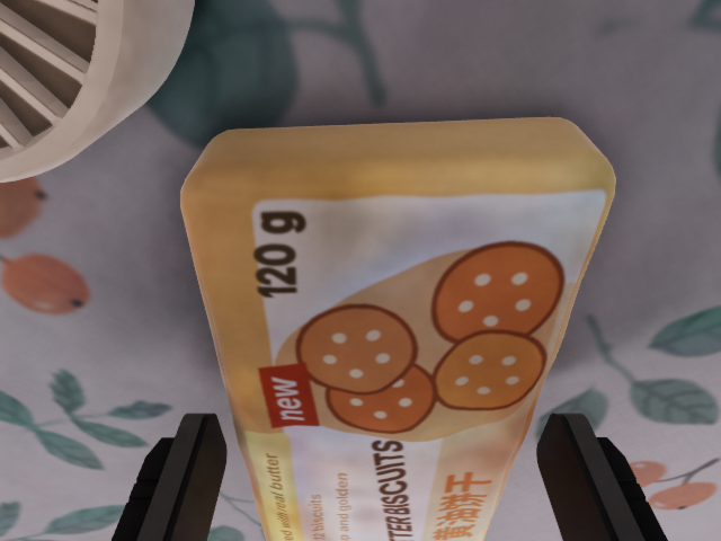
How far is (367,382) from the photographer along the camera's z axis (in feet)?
0.310

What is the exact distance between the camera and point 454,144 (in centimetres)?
7.6

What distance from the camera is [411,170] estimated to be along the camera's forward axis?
72 millimetres

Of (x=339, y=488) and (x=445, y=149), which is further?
(x=339, y=488)

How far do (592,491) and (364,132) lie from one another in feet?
0.287

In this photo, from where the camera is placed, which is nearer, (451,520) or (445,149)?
(445,149)

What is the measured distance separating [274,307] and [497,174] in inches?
1.82

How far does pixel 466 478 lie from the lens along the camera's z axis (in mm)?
121

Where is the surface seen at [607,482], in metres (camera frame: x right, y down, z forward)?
(0.053, 0.045, 0.094)

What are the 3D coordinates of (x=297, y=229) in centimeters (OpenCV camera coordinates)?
(-1.1, -0.7, 7.4)

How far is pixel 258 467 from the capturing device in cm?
11.9

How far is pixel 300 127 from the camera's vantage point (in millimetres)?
84

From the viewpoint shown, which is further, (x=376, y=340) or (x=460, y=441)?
(x=460, y=441)

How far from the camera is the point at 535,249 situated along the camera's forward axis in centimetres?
7.6

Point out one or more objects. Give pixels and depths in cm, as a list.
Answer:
- yellow biscuit package (410, 386): 9.6 cm

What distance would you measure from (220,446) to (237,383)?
3.0 centimetres

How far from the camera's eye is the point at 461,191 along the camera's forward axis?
71mm
